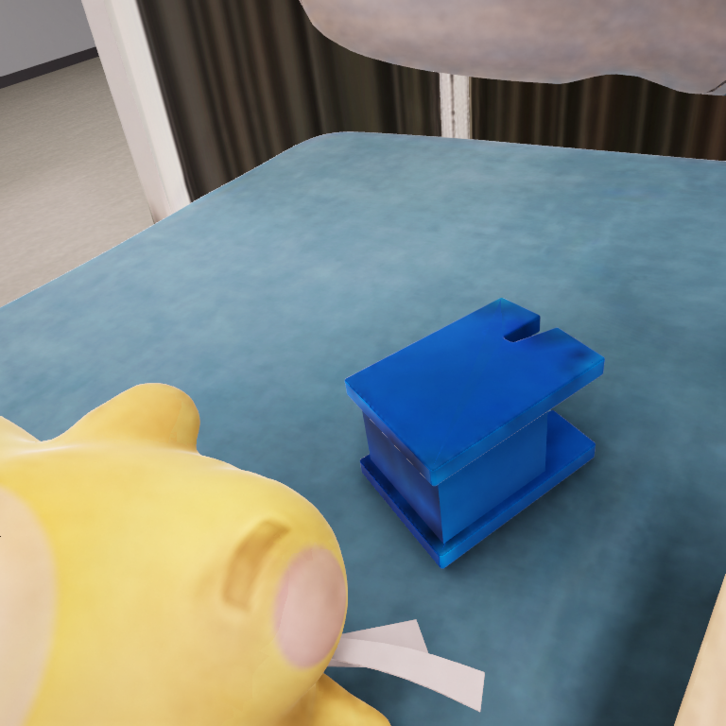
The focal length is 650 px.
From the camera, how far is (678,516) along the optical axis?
0.259 m

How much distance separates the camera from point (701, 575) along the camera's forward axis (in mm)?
238

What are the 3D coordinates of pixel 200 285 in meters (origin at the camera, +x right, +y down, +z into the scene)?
(-0.117, -0.056, 0.472)

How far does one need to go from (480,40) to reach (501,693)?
0.200m

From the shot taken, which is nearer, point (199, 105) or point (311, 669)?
point (311, 669)

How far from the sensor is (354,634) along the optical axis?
0.191 m

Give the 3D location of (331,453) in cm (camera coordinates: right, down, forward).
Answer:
(-1.5, 4.3, 31.4)

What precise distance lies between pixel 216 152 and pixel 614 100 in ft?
1.765

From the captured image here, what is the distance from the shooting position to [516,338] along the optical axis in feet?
0.929

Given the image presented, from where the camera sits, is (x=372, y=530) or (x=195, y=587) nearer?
(x=195, y=587)

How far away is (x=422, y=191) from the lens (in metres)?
0.555

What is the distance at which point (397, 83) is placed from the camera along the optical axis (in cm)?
94.6

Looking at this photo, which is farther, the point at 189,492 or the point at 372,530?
the point at 372,530

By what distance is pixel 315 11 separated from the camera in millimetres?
184

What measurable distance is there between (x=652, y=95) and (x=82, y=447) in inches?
33.50

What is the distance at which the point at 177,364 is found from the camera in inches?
15.48

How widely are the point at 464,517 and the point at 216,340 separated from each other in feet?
0.708
